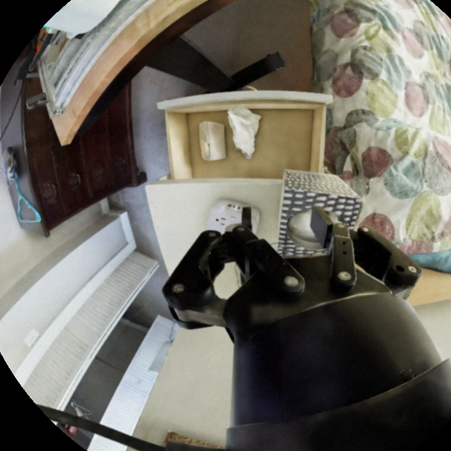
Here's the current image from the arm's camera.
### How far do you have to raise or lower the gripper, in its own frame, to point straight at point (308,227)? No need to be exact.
0.06 meters down

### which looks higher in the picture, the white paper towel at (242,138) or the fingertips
the white paper towel at (242,138)

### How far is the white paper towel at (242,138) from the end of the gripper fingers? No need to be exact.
0.35 meters

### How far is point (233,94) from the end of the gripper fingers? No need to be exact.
0.32 meters

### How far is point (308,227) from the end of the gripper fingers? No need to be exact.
0.12 meters

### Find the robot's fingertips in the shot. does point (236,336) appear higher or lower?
lower

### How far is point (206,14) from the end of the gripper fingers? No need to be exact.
0.39 meters

